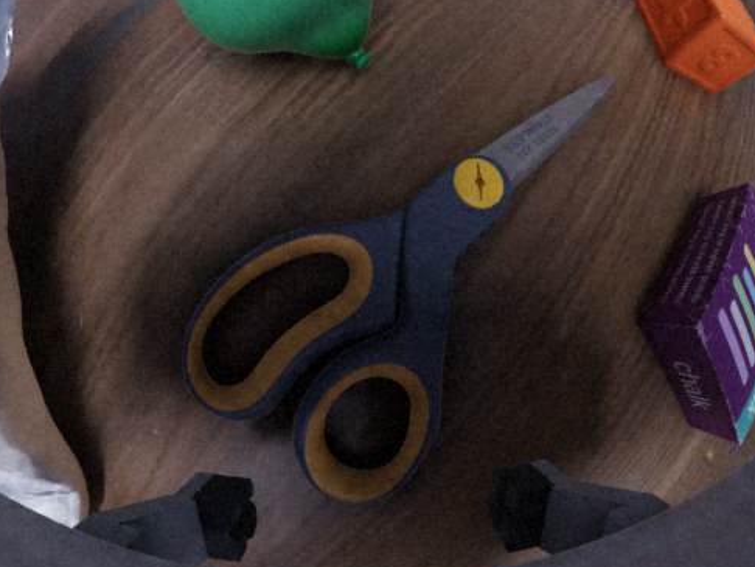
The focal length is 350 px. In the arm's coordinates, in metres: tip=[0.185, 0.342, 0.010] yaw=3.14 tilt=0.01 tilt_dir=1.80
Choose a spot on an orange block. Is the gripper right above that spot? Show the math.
Orange block: at (667, 59)
Going straight down, the gripper lands at: (370, 459)
Gap right in the picture ~ 0.168 m
Gap up in the picture ~ 0.170 m
Picture right, in the arm's axes = (cos(yaw), sin(yaw)) = (cos(3.14), sin(3.14)) = (-1.000, 0.002)
Picture up, in the arm's axes = (-sin(yaw), cos(yaw)) = (-0.002, -1.000)
Move = gap right * picture right + gap up * picture up = 0.168 * (-1.000, 0.002) + 0.170 * (-0.002, -1.000) = (-0.168, -0.170) m
Goal = tip + move = (0.185, 0.342) + (-0.168, -0.170) = (0.017, 0.172) m
Length of the move = sqrt((-0.168)**2 + (-0.170)**2) = 0.239 m
Lined up (within 0.02 m)? 0.239 >= 0.02, so no
